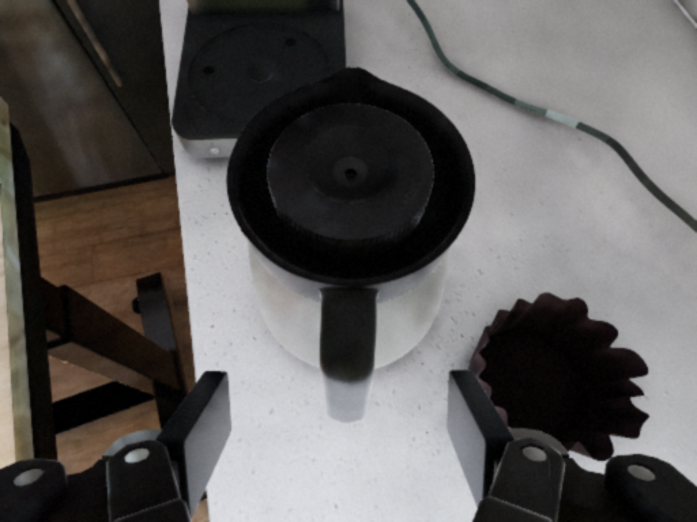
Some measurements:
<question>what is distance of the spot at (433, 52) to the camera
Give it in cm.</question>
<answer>51.6 cm</answer>
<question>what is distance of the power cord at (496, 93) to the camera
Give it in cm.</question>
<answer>48.2 cm</answer>
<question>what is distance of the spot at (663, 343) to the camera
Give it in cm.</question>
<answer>37.2 cm</answer>
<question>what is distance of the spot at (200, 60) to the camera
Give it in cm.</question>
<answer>45.5 cm</answer>
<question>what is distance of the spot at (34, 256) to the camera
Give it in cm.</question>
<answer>62.6 cm</answer>
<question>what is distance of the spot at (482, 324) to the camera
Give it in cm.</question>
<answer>37.9 cm</answer>
